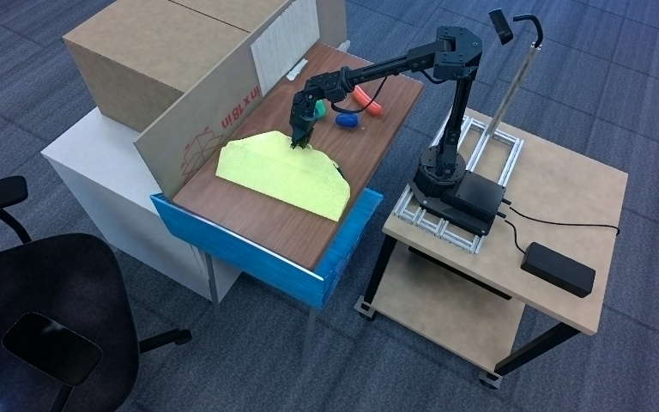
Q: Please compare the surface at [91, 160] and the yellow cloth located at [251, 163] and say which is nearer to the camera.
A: yellow cloth located at [251, 163]
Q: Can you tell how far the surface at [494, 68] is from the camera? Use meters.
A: 2.291
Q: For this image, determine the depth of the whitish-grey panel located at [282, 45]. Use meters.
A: 1.131
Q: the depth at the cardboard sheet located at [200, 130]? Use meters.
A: 0.962
